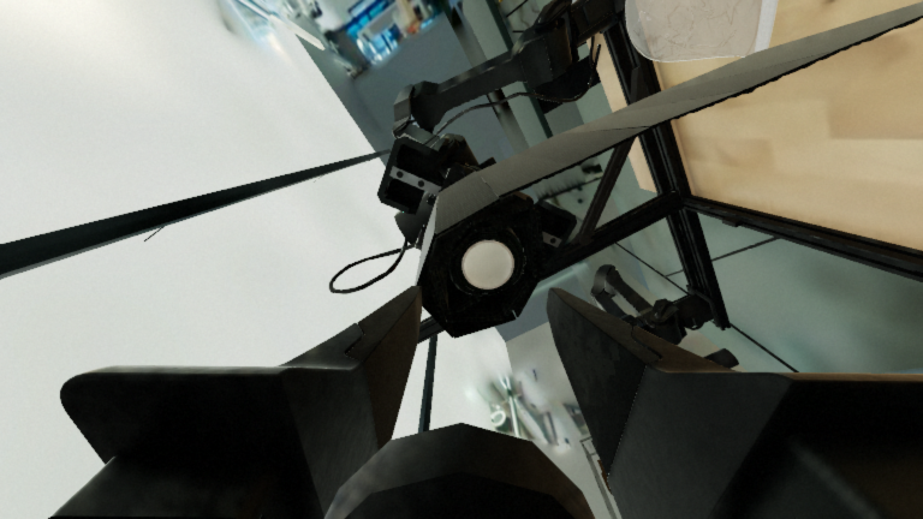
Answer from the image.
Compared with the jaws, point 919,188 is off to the right.
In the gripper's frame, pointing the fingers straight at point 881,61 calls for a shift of 330 millimetres right and 111 millimetres up.
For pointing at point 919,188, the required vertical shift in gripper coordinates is up.
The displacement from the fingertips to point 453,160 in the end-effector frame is 19 millimetres left, 25 millimetres up and 310 millimetres forward.
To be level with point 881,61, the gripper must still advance 184 millimetres.
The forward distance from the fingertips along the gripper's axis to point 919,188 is 161 millimetres.
